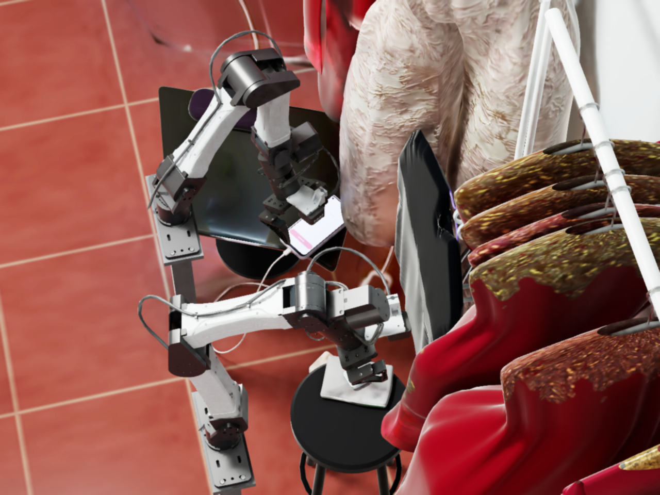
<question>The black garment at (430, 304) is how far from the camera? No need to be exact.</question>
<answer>3.4 metres</answer>
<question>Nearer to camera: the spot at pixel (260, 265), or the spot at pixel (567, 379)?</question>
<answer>the spot at pixel (567, 379)</answer>
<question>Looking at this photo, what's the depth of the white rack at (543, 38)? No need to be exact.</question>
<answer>2.8 metres</answer>
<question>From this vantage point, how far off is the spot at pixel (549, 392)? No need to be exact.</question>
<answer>2.7 metres</answer>
